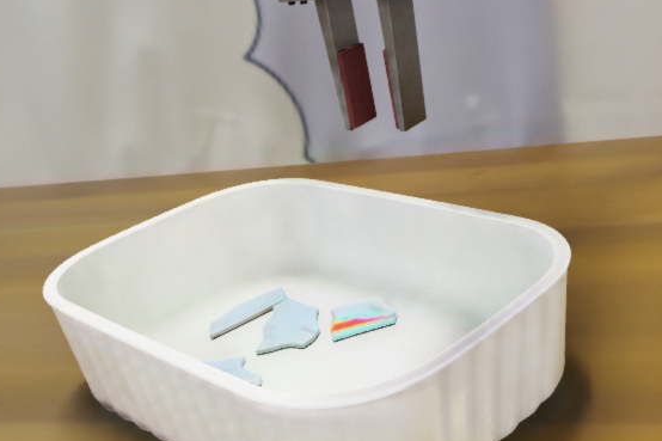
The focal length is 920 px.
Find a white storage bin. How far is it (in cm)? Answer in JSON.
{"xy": [130, 326], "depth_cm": 50.0}
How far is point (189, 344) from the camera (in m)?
0.498
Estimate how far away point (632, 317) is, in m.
0.460
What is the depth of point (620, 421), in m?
0.382
